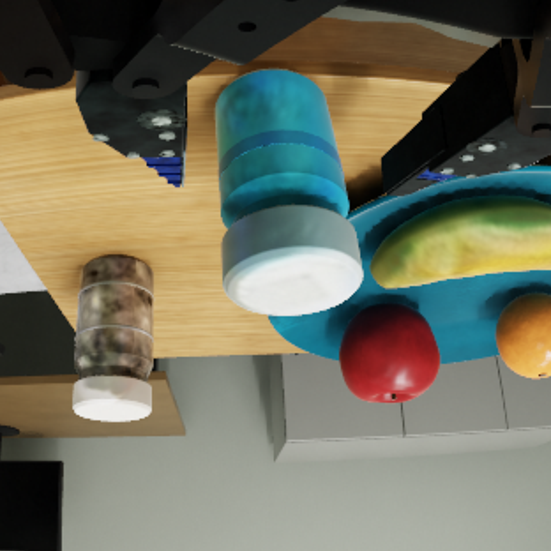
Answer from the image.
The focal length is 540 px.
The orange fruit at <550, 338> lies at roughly 32.8 cm from the camera.
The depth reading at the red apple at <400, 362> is 33.1 cm.
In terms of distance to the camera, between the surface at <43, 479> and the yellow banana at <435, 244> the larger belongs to the surface at <43, 479>.
